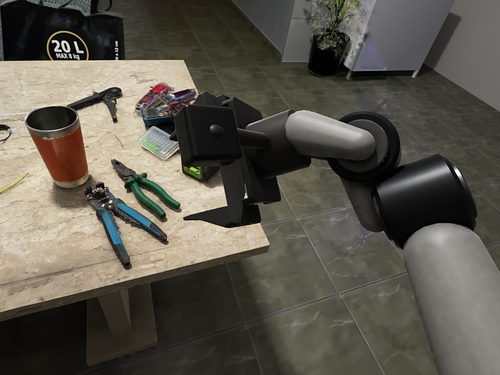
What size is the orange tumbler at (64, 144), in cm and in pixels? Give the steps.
True size ≈ 16.8 cm
Edge pixels: (45, 106), (83, 182)
Size in pixels = √((83 − 45)² + (182 − 106)²) = 85 px
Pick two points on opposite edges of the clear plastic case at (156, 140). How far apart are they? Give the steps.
True size ≈ 9.4 cm
Edge pixels: (144, 132), (174, 152)
Size in pixels = √((174 − 144)² + (152 − 132)²) = 36 px
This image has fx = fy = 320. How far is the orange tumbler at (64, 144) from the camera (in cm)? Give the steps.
Distance = focal length × true size ÷ size in pixels = 320 × 16.8 ÷ 85 = 63.2 cm
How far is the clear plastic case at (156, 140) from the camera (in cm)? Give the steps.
Distance = focal length × true size ÷ size in pixels = 320 × 9.4 ÷ 36 = 83.6 cm
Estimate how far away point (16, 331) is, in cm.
108.1
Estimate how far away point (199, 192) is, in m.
0.726
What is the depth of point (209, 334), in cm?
117.1
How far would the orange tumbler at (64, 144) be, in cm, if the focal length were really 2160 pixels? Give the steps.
Distance = focal length × true size ÷ size in pixels = 2160 × 16.8 ÷ 85 = 426.9 cm
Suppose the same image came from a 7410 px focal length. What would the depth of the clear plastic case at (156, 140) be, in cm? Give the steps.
Distance = focal length × true size ÷ size in pixels = 7410 × 9.4 ÷ 36 = 1934.8 cm
